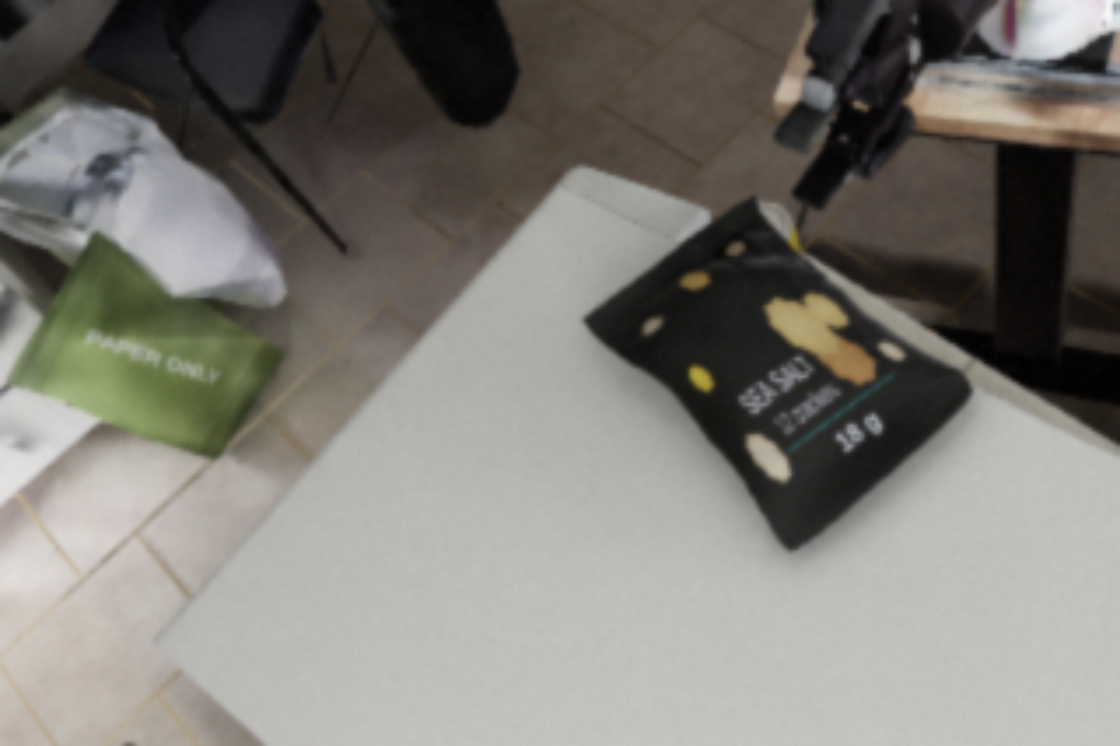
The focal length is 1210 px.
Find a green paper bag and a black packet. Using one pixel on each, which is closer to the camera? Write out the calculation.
Green paper bag: at (180, 351), depth: about 213.1 cm
Black packet: at (764, 362), depth: about 61.4 cm
Comparison: 61.4 < 213.1
Closer: black packet
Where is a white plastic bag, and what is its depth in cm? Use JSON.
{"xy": [173, 225], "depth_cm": 203.8}
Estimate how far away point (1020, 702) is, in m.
0.544
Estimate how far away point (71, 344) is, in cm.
192.5
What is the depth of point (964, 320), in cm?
210.2
